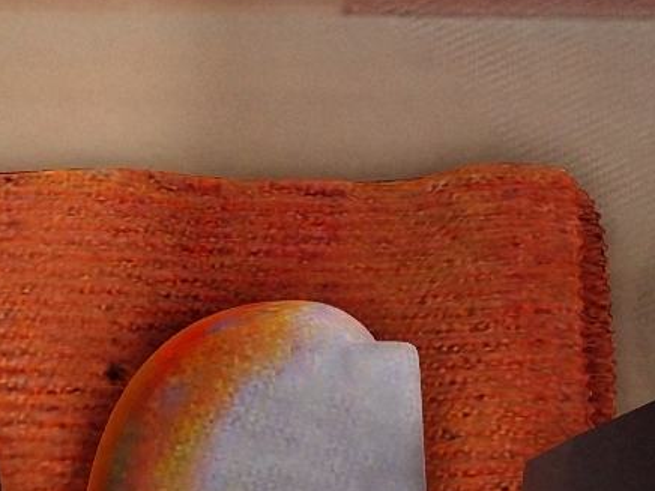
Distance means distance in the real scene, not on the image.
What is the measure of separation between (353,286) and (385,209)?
0.037 ft

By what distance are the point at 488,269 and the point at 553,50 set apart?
0.037 m

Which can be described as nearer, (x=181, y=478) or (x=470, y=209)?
(x=181, y=478)

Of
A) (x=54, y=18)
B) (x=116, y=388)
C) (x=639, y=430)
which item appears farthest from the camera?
(x=54, y=18)

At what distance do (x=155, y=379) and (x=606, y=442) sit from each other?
50mm

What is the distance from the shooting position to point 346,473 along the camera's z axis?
0.107 metres

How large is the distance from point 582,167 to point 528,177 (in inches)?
0.50

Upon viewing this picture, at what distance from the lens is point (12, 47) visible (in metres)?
0.145

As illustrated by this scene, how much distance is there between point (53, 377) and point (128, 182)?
0.027 metres

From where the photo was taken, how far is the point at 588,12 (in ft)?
0.488

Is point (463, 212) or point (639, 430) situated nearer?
point (639, 430)

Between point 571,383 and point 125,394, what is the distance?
0.053 meters

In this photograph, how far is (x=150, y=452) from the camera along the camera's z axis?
0.345 ft

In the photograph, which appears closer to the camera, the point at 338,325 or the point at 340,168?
the point at 338,325

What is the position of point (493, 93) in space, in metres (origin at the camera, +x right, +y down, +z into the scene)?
(0.023, -0.021, 0.145)

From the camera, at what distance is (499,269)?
129mm

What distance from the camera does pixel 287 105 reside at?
14.4cm

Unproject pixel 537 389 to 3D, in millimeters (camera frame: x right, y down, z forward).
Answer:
(25, 17, 124)

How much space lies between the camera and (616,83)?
0.478ft

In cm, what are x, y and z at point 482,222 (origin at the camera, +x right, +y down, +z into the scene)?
(2.0, -0.3, 13.2)

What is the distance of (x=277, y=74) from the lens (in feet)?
0.476

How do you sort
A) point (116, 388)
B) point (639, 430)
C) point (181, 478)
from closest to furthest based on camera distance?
point (639, 430) → point (181, 478) → point (116, 388)

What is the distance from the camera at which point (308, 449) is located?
0.350ft
